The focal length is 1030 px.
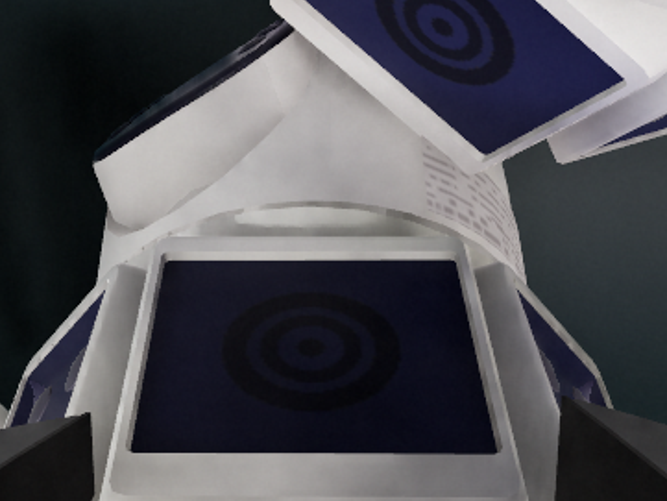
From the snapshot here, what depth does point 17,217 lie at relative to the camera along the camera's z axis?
27.4cm

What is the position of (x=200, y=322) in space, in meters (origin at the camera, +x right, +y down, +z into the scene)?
(-0.020, 0.011, 0.155)

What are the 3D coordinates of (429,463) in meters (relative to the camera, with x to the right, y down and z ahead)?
(0.012, 0.026, 0.131)

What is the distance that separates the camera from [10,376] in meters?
0.283

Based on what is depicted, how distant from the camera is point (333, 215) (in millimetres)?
179

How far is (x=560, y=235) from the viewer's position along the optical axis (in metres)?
0.279

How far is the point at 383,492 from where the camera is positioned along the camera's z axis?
0.127m

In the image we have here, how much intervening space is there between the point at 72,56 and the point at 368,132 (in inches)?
4.28

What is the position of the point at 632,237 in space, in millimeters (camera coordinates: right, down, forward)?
(79, -4, 280)

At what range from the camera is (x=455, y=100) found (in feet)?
0.601

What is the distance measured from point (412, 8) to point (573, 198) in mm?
122

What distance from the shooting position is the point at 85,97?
0.267 meters

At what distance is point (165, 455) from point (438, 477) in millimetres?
34

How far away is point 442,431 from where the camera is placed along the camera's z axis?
5.43 inches

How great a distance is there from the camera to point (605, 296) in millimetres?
283
